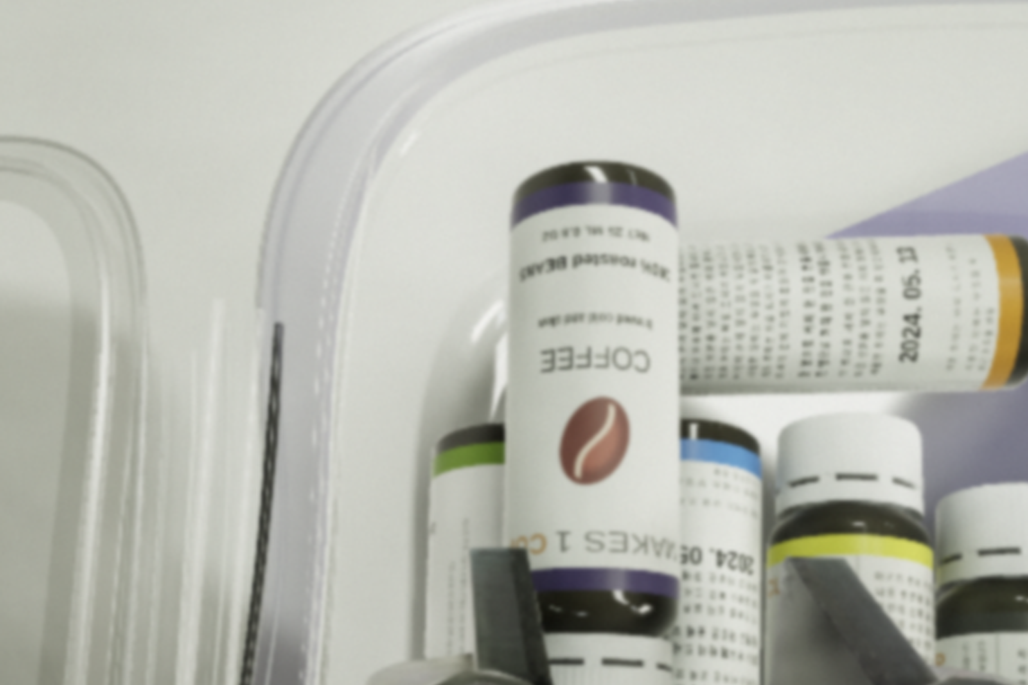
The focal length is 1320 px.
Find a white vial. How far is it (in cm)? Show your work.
Location: (616, 300)
Edges: (504, 454), (678, 454)
Size in the image = 678 - 504 = 174 px
Actual size: about 2.3 cm
Distance from the camera = focal length * actual size / size in the image = 1320 * 2.3 / 174 = 17.4 cm
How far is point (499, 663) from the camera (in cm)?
13.5
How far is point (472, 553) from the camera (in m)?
0.16
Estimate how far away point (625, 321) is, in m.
0.17
